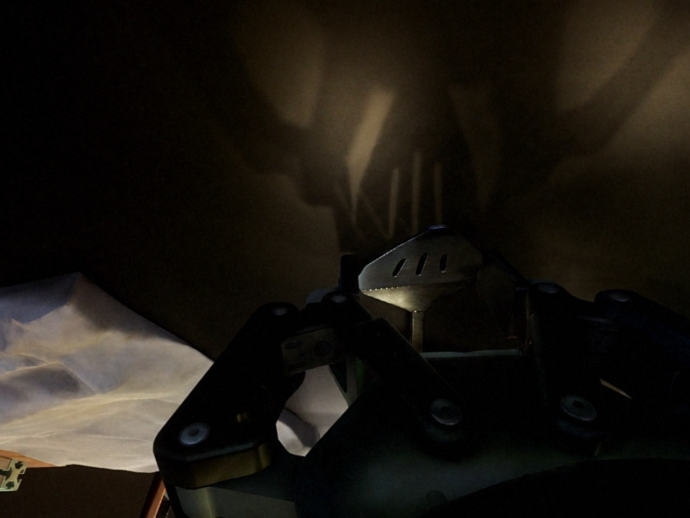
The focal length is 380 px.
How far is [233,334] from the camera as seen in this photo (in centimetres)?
24.0

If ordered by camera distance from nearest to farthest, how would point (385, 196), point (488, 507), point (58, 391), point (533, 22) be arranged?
point (488, 507)
point (533, 22)
point (385, 196)
point (58, 391)

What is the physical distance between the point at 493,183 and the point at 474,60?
0.165 feet

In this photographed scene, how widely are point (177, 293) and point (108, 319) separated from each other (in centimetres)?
3.4

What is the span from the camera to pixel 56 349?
7.29 inches

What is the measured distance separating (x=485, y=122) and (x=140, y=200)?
0.126 meters

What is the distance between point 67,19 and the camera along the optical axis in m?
0.095

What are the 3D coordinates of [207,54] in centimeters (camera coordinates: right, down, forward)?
(-3.7, -5.5, 10.2)

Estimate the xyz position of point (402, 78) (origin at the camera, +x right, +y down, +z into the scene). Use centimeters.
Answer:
(1.7, -5.2, 11.0)

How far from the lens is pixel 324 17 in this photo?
0.096m

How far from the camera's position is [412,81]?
11.1 cm

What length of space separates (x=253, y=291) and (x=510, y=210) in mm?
128

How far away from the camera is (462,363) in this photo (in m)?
0.096

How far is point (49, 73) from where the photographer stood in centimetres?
10.5

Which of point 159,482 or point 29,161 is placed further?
point 159,482

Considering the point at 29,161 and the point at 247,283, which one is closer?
the point at 29,161

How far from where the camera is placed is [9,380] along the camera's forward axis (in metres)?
0.211
